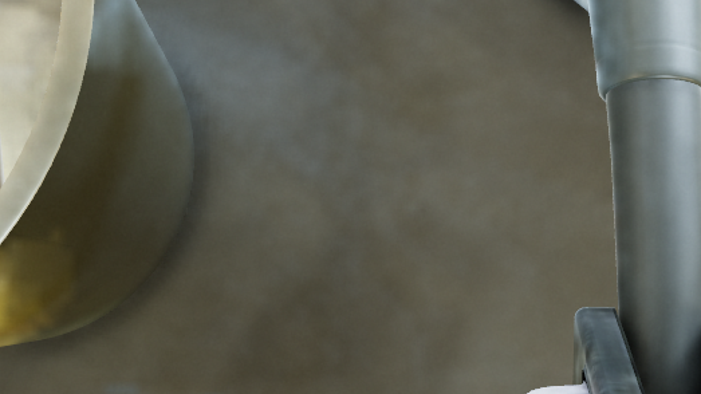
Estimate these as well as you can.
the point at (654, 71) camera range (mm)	166
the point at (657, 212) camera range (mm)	159
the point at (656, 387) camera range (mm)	149
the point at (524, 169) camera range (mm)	327
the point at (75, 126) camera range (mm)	182
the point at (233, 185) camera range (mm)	327
